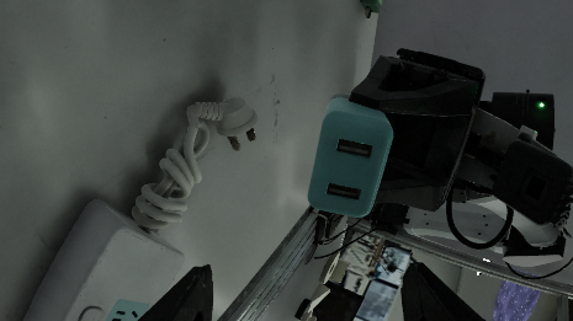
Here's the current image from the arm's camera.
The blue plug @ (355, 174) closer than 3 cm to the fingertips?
No
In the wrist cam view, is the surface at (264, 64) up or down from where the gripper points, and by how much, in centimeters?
Up by 2.5 cm
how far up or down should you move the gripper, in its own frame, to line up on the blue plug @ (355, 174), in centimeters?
Up by 2.5 cm
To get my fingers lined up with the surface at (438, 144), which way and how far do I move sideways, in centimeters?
Right by 8.5 cm
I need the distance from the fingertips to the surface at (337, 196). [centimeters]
3.6 cm
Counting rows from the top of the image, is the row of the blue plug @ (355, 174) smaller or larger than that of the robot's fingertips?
Smaller
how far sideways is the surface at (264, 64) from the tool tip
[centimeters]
Left by 3.3 cm
